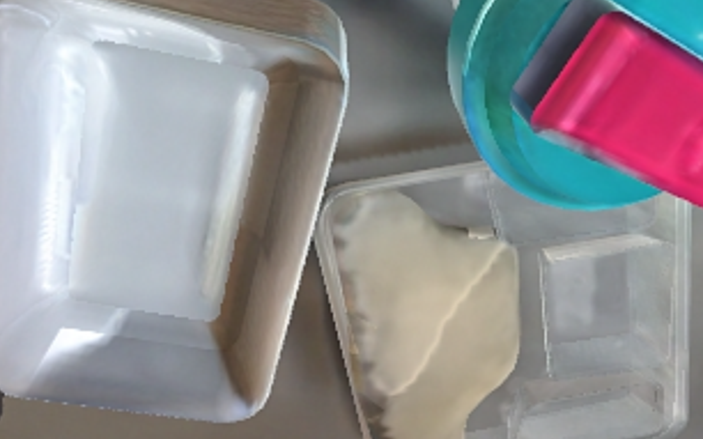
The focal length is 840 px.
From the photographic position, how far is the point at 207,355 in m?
0.364

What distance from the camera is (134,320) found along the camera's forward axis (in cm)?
36.0

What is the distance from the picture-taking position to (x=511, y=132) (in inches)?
9.17

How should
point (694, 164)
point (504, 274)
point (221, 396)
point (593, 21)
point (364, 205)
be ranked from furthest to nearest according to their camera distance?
point (504, 274) > point (364, 205) > point (221, 396) > point (694, 164) > point (593, 21)

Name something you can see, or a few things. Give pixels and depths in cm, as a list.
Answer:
- beige food (460, 320): 42.0 cm
- shaker bottle (628, 76): 21.0 cm

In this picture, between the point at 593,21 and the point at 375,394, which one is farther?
the point at 375,394

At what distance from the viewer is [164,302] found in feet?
1.178

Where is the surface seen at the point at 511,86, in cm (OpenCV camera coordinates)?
(4.4, -3.6, 22.5)

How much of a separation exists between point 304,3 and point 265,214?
8.2cm

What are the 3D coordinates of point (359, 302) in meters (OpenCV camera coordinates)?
(0.005, 0.039, 0.401)

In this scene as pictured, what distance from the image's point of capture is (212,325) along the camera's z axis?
365mm

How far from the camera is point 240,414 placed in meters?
0.350

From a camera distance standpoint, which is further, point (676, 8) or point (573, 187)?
point (573, 187)

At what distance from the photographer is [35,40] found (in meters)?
0.285

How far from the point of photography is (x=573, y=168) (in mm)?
239

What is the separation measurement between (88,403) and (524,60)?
8.80 inches

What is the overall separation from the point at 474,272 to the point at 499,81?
19.0 cm
